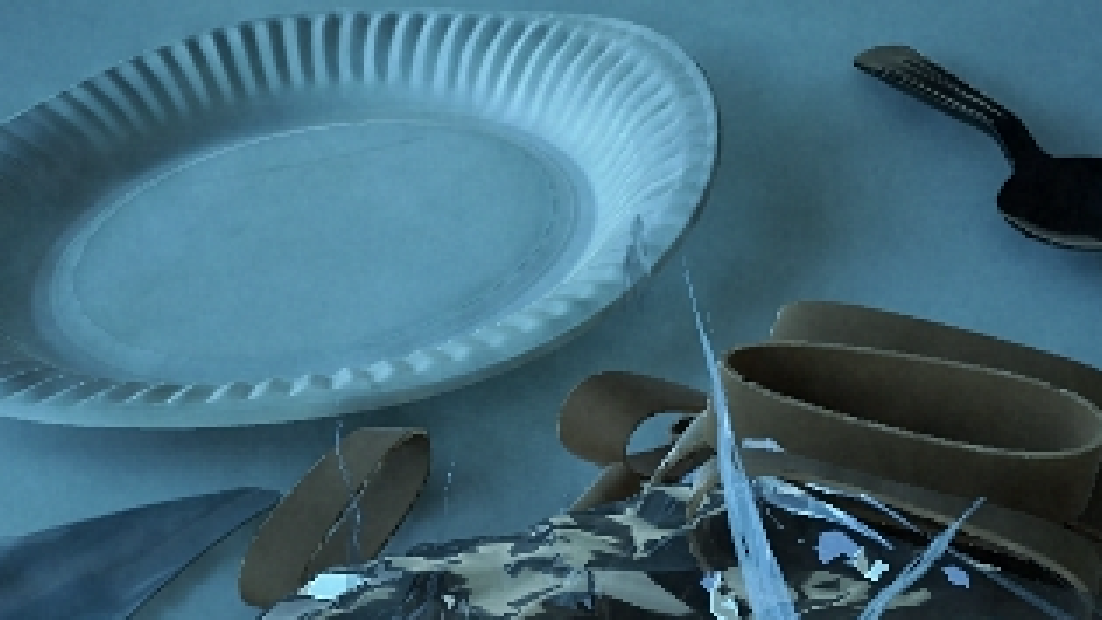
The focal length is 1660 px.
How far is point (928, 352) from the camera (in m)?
0.235
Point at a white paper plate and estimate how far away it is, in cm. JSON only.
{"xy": [365, 190], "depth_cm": 46.0}
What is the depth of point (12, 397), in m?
0.361
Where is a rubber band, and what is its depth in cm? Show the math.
Location: (1009, 534)
Edges: (757, 448), (1101, 569)
Apparent size = √((1101 − 757)² + (569 − 448)²) = 365 px
True size ≈ 4.5 cm
Distance from the camera = focal length × true size / apparent size = 1660 × 4.5 / 365 = 20.5 cm
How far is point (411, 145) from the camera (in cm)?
48.0
